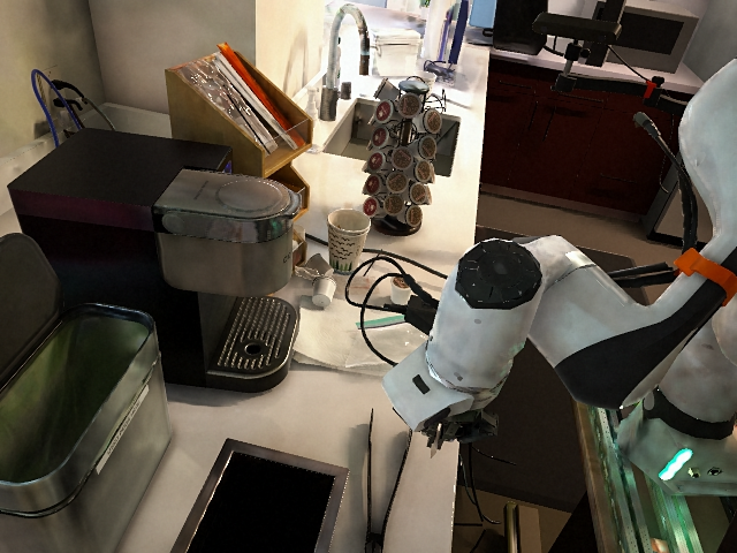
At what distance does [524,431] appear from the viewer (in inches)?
76.30

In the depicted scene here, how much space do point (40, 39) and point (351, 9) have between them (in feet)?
2.60

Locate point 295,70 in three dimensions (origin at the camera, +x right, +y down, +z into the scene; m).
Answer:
(-0.223, -0.627, 1.629)

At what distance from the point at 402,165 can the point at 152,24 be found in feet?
2.39

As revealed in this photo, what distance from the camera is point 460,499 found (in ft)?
5.61

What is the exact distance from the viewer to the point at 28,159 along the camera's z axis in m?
1.20

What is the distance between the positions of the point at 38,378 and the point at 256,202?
32.3cm

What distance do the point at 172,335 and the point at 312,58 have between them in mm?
1289

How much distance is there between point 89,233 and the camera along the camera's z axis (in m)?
0.69

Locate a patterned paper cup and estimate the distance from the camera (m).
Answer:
(350,257), 1.093 m

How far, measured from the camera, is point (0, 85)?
1.11 metres

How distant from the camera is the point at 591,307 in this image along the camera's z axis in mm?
470

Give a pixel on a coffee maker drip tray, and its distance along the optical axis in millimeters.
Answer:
[259,327], 919 millimeters

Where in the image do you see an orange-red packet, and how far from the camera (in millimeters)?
[281, 119], 959 millimeters

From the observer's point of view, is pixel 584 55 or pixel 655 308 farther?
pixel 584 55

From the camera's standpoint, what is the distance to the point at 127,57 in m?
1.37

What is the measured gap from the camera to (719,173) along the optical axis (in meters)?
0.46

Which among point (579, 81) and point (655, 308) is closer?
point (655, 308)

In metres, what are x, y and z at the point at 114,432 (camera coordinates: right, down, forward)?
(-0.277, 0.170, 0.583)
